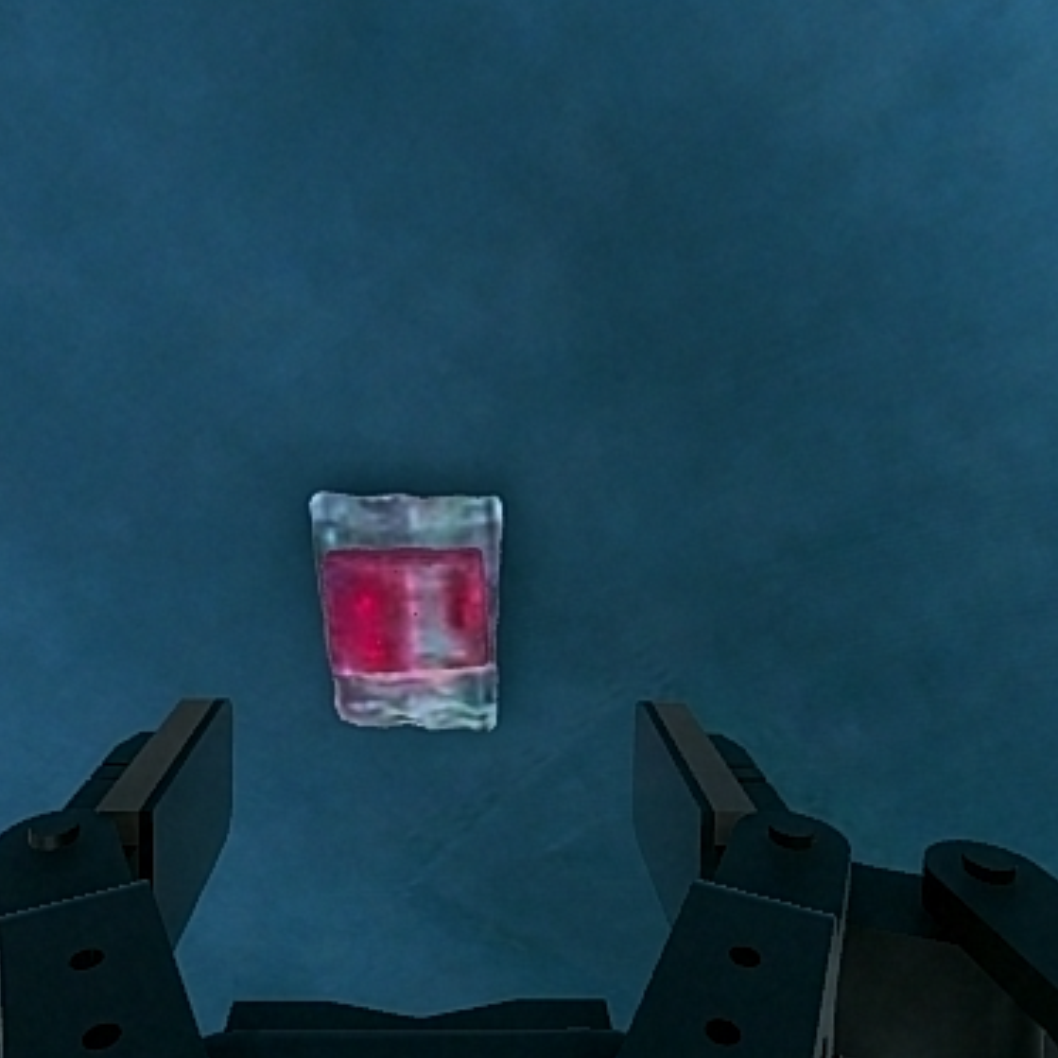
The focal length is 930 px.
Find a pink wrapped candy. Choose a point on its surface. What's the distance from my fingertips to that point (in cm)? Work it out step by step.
Where the fingertips would meet: pixel (434, 764), depth ≈ 14.3 cm
Pink wrapped candy: pixel (418, 622), depth ≈ 21.2 cm
Ahead = object depth - fingertip depth = 21.2 - 14.3 = 6.9 cm
Right of the fingertips ≈ -0.7 cm
Down from the fingertips ≈ -0.5 cm
Distance = sqrt(ahead^2 + right^2 + down^2) = sqrt(6.9^2 + (-0.7)^2 + (-0.5)^2) = 7.0 cm
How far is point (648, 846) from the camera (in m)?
0.135
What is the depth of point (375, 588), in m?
0.207
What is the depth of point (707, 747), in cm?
12.6
